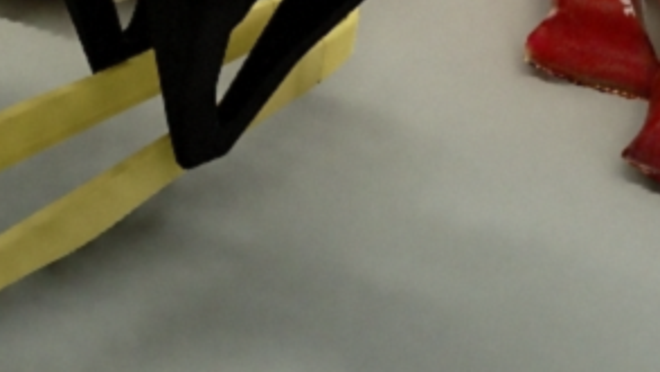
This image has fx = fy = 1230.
From the lens, point (1, 138) is about twenty-nine centimetres away.
Point (172, 30) has a depth from the camera of twenty-five centimetres.
The depth gap between point (5, 246) and the farther point (631, 37) is eleven centimetres.
The vector from point (1, 138) to point (102, 226) has a length of three centimetres.
Point (627, 156) lies at roughly thirty-five centimetres from the camera.
